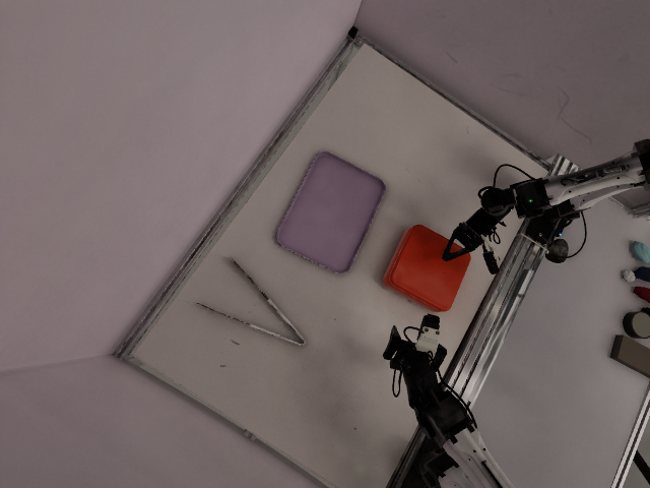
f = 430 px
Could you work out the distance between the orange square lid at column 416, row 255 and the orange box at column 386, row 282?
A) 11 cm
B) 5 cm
A
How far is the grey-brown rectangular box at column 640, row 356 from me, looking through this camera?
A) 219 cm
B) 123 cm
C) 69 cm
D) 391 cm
B
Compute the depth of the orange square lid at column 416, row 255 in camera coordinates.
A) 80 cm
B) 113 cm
B
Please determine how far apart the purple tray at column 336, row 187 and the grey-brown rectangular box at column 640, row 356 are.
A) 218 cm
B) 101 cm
B
